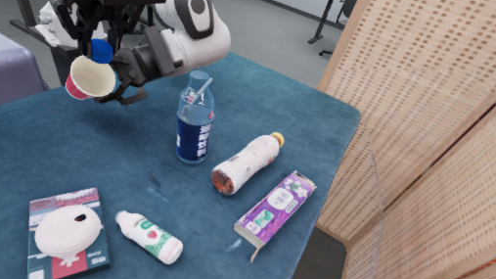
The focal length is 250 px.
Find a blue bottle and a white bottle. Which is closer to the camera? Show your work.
Blue bottle: at (190, 109), depth: about 45.5 cm
White bottle: at (253, 155), depth: about 53.1 cm
Compare the depths: 45.5 < 53.1
Answer: blue bottle
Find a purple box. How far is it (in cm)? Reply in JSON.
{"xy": [296, 189], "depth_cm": 51.9}
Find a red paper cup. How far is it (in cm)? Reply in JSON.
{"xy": [100, 78], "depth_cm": 55.2}
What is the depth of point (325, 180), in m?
0.610
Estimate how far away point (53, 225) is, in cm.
36.5
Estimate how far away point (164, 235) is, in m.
0.387
